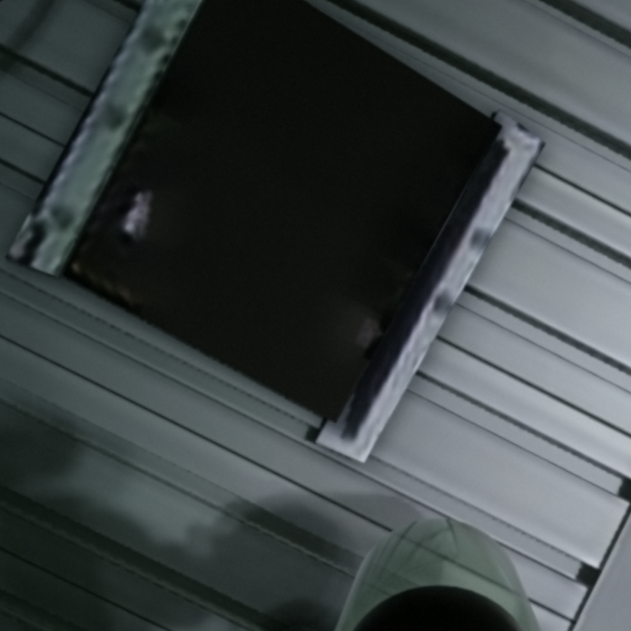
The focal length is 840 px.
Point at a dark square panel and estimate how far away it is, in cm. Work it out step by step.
Location: (224, 91)
Edges: (92, 96), (455, 302)
Size in the image = sqrt((455 - 92)^2 + (302 - 96)^2) = 417 px
Actual size: about 18.2 cm
Depth = focal length * actual size / size in the image = 840 * 18.2 / 417 = 36.7 cm
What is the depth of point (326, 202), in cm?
36.9
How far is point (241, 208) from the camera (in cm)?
36.9
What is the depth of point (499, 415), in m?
0.402
